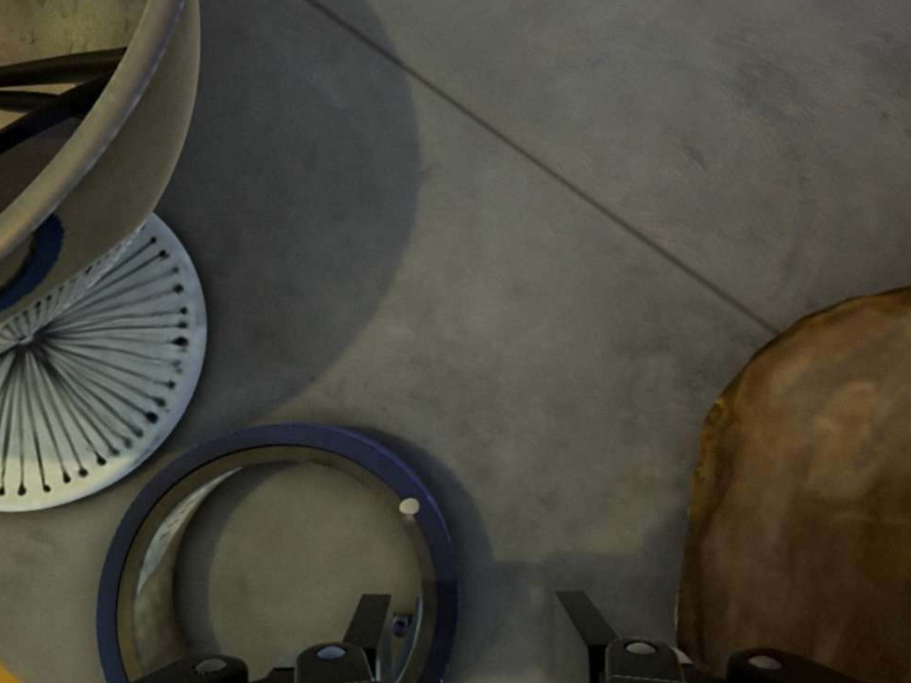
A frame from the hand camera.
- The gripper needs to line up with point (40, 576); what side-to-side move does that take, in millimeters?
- Roughly 128 mm to the left.
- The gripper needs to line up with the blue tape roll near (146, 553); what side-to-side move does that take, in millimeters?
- Roughly 86 mm to the left.
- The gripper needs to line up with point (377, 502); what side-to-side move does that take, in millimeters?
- Roughly 27 mm to the left.
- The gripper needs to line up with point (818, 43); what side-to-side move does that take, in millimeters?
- Roughly 121 mm to the right.
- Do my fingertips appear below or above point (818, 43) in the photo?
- The fingertips appear below point (818, 43) in the photo.
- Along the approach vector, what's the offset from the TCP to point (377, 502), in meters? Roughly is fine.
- That'd be 0.04 m.
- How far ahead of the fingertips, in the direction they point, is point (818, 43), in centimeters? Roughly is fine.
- 4 cm.
